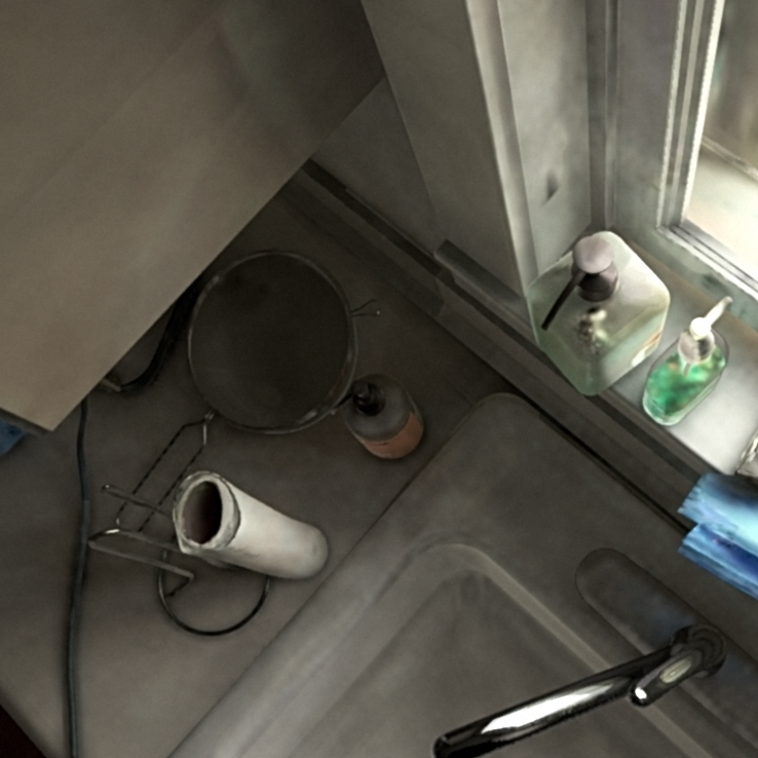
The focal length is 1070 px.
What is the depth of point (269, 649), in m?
1.08
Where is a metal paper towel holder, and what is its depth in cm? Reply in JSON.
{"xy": [182, 584], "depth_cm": 111.8}
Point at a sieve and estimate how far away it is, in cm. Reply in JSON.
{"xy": [271, 371], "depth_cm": 117.4}
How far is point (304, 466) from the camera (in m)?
1.14
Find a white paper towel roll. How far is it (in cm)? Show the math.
Pixel: (220, 506)
Opposite edges: (240, 565), (257, 500)
Size in pixels = √((257 - 240)² + (565 - 500)²) = 67 px
True size ≈ 5.7 cm
Depth = focal length × true size / size in pixels = 1070 × 5.7 / 67 = 91.0 cm
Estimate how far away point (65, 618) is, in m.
1.14
